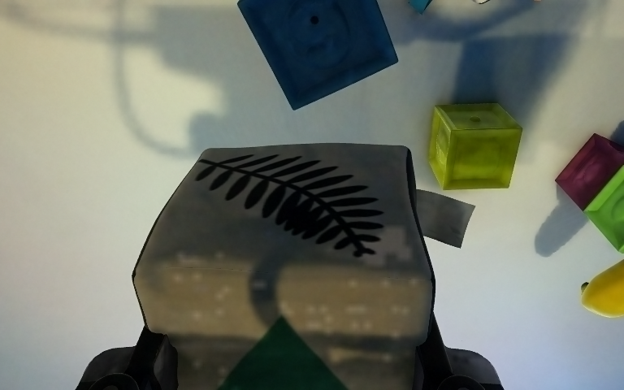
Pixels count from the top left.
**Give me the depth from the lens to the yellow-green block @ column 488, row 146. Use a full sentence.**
The camera sees the yellow-green block @ column 488, row 146 at a depth of 351 millimeters.

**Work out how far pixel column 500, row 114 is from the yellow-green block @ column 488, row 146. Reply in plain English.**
Straight-line distance, pixel column 500, row 114 to the yellow-green block @ column 488, row 146: 37 millimeters.

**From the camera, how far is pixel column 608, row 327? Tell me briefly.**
Pixel column 608, row 327 sits 534 millimeters from the camera.

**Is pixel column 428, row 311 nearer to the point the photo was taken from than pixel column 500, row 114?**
Yep

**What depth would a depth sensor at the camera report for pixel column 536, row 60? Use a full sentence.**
The distance from the camera to pixel column 536, row 60 is 366 millimeters.

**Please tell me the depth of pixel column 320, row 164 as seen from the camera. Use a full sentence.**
The distance between the lens and pixel column 320, row 164 is 158 millimeters.

